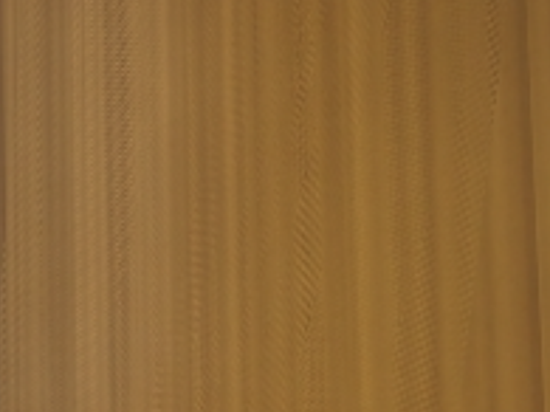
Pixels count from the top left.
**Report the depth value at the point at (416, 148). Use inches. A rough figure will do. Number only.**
12

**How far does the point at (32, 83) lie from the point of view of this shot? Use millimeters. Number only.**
470

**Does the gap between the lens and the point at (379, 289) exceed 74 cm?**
nope

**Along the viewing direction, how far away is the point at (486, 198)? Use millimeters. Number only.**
277

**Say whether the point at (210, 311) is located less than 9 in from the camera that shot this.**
nope

